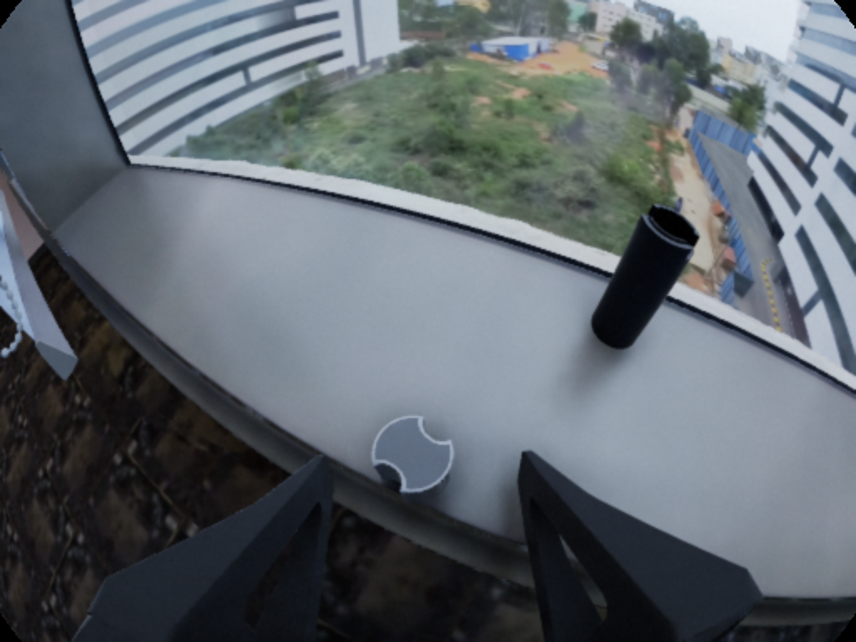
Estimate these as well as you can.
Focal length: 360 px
lateral correction for the surface at (395, 254):
0.6 inches left
lateral correction for the surface at (672, 378):
4.3 inches right
lateral correction for the surface at (560, 380):
2.1 inches right
axial distance tip to the surface at (672, 378):
1.3 inches
the surface at (395, 254) depth along approach from the gripper tips:
3.9 inches
